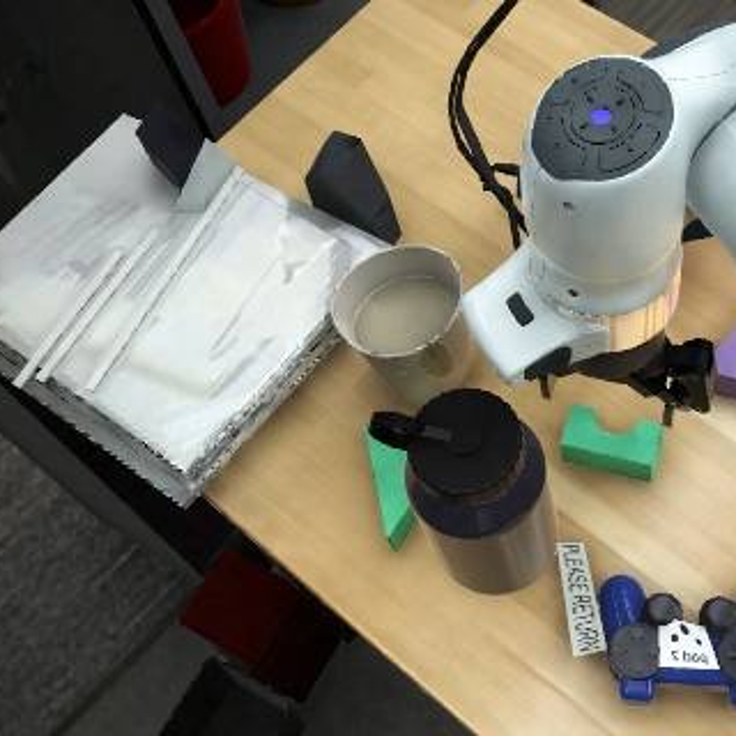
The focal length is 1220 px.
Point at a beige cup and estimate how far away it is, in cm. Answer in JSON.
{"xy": [419, 350], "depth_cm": 91.7}
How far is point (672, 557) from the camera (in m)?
0.94
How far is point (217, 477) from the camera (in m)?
1.01
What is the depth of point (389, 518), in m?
0.94
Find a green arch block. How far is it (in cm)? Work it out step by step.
Position in the image: (585, 431)
Endpoints: (563, 430), (659, 454)
Size in the image = √((659 - 563)² + (454 - 430)²) = 99 px
True size ≈ 7.7 cm
Distance = focal length × true size / size in the image = 1220 × 7.7 / 99 = 94.9 cm
